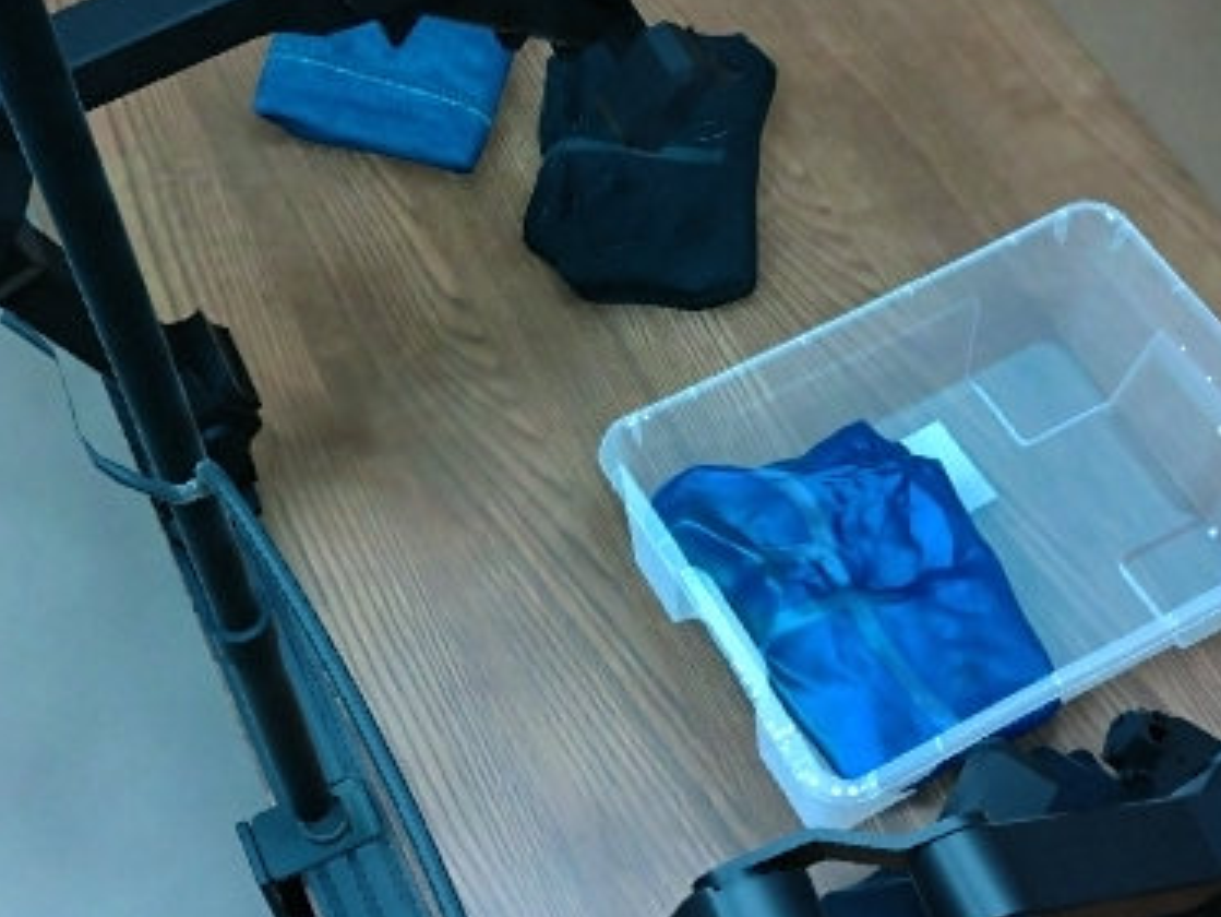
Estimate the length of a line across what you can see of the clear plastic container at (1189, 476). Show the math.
Physical size ≈ 28.0 cm
Edge pixels: (881, 298), (1089, 689)
Size in pixels = √((1089 − 881)² + (689 − 298)²) = 443 px
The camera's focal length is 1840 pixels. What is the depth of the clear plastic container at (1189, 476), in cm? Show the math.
Distance = focal length × physical size ÷ size in pixels = 1840 × 28.0 ÷ 443 = 116.3 cm
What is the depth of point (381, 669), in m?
1.207
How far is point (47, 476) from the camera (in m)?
2.187
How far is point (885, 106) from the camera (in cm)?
142.8
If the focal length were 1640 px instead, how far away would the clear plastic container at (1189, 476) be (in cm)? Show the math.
Distance = focal length × physical size ÷ size in pixels = 1640 × 28.0 ÷ 443 = 103.7 cm
